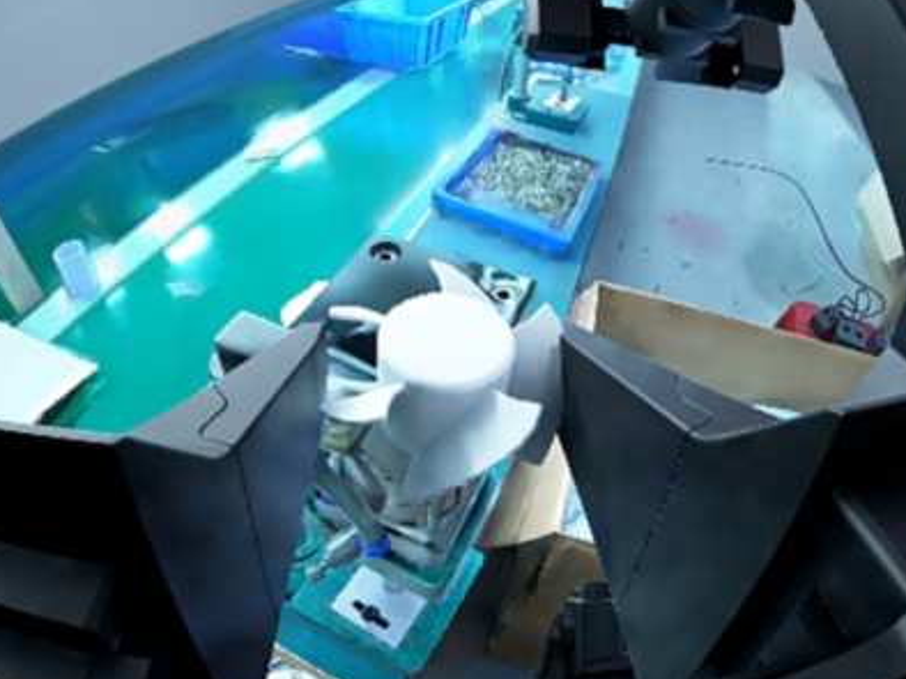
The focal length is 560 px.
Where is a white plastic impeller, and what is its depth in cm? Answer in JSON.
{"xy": [449, 380], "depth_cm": 8.6}
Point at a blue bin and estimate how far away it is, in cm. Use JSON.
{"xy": [428, 21], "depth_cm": 134.6}
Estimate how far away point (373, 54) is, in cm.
148.8
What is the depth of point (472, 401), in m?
0.088
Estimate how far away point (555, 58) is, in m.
0.328
